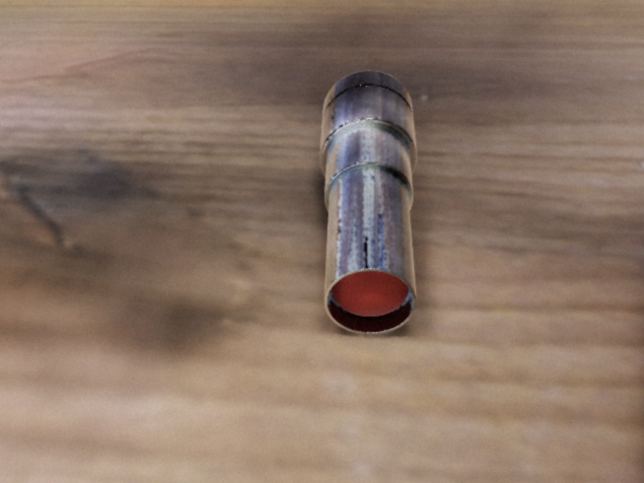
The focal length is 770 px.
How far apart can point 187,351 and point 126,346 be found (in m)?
0.01

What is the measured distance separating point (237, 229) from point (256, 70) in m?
0.07

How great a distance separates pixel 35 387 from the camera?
115mm

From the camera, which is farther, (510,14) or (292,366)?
(510,14)

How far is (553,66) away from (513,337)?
10.5cm

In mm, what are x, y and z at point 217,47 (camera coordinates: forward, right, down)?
(218, -30, -55)

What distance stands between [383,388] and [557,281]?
0.04 m

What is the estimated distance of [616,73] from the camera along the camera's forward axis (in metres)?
0.20

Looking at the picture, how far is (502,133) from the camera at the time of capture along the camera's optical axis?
0.18 m

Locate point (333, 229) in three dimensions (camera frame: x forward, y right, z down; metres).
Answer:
(0.127, 0.002, -0.002)

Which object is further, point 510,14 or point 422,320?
point 510,14

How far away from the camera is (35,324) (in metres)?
0.13

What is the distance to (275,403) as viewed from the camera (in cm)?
11.3

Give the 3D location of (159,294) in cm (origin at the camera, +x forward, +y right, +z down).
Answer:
(13.2, -2.9, 0.9)

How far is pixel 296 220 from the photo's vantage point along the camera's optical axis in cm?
15.0

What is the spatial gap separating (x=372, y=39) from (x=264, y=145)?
0.212 feet

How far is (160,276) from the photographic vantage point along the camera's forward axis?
0.14 metres

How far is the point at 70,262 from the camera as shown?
13.9 centimetres

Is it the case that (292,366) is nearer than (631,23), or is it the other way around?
(292,366)

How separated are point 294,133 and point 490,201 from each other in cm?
4.9

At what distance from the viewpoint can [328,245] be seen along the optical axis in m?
0.13
